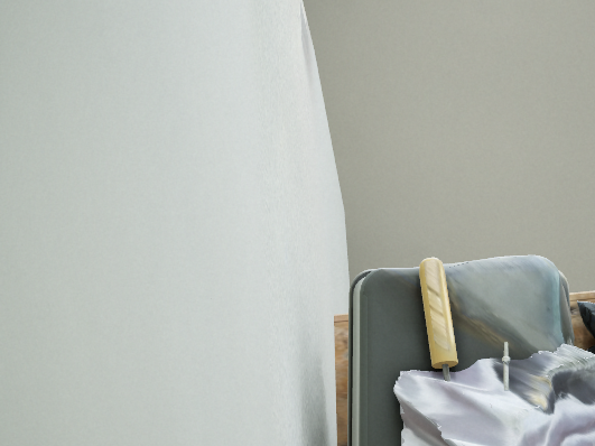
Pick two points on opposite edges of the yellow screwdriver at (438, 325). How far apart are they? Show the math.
Actual size ≈ 9.9 cm
Edge pixels: (429, 257), (447, 381)
Apparent size = sqrt((447 - 429)^2 + (381 - 257)^2) = 125 px
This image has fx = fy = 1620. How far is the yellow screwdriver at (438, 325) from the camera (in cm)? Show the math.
Depth = focal length * actual size / apparent size = 1620 * 9.9 / 125 = 128.3 cm
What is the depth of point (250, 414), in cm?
96.9
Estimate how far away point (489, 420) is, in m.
1.206
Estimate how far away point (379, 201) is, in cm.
223.6
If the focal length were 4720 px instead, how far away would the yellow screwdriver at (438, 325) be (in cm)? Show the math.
Depth = focal length * actual size / apparent size = 4720 * 9.9 / 125 = 373.8 cm
